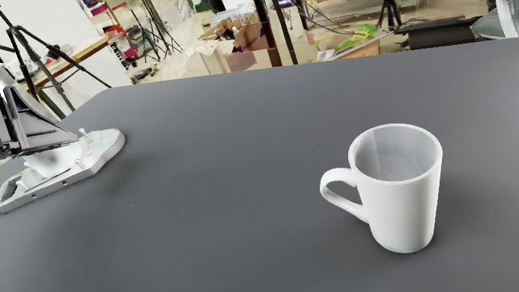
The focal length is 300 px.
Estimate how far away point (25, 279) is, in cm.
47.3
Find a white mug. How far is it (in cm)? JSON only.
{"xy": [381, 171], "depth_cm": 35.5}
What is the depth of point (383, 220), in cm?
30.5
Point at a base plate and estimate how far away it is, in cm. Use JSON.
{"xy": [33, 181], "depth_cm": 67.2}
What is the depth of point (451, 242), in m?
0.331
